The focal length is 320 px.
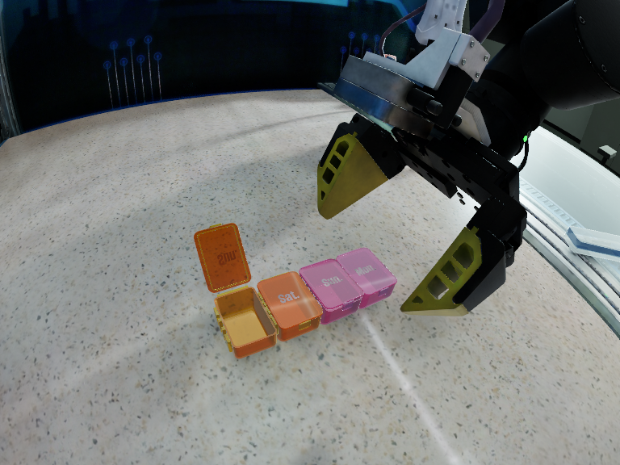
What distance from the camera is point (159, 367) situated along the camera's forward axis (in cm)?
16.5

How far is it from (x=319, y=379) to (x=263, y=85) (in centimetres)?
67.2

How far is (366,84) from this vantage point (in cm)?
13.2

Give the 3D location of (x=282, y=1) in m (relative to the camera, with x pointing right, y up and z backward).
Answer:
(-0.058, 0.498, -0.569)

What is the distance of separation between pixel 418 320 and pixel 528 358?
0.299ft

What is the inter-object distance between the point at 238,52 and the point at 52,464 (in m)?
0.724

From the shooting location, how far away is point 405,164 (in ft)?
0.831

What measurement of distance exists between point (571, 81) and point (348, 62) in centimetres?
11.7

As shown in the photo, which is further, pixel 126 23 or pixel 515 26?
pixel 126 23

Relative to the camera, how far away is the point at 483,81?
17.0cm

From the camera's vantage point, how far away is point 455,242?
0.504 feet

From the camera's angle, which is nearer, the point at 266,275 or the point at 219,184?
the point at 266,275

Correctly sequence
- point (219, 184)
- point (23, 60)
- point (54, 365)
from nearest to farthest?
point (54, 365)
point (219, 184)
point (23, 60)

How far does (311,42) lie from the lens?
65.5 cm

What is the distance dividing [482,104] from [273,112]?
409mm

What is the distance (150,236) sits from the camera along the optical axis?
0.254 m

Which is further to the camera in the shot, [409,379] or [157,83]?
[157,83]

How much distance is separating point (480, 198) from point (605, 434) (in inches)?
7.88

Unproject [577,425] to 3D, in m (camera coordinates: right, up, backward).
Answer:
(0.181, -0.131, -0.136)

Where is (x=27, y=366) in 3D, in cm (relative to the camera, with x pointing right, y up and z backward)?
(-18.7, -8.9, -14.2)

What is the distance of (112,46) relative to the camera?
1.602 ft

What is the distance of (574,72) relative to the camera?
0.345 feet

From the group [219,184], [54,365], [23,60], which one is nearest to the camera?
[54,365]
